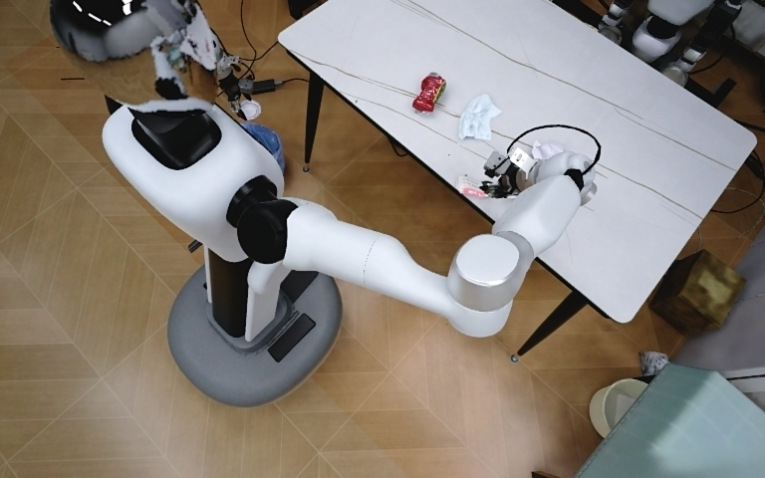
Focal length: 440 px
**width of the brown box seen at x=687, y=282 (feet)?**
Approximately 0.9 ft.

**How far away from the viewer does the brown box seen at x=687, y=282 sit (feet)?**
Approximately 5.6 ft.

